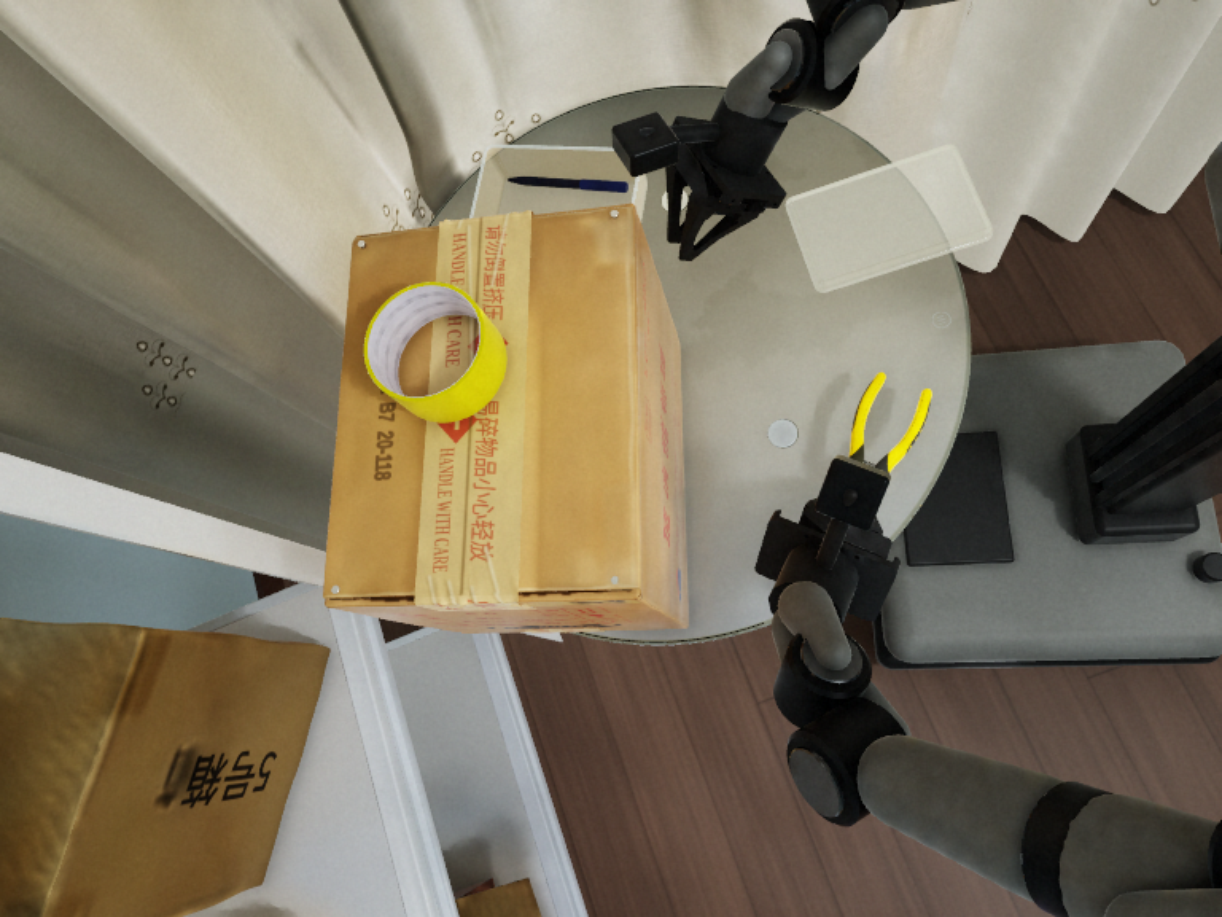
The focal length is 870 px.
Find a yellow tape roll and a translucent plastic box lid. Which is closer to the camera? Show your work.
Yellow tape roll: at (425, 303), depth: about 60.5 cm
Translucent plastic box lid: at (941, 195), depth: about 85.0 cm
Compare the depths: 60.5 < 85.0
Closer to the camera: yellow tape roll
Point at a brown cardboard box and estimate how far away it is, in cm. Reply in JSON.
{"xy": [495, 500], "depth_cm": 58.2}
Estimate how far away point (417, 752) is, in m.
1.152
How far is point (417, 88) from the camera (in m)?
0.780
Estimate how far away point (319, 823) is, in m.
0.765
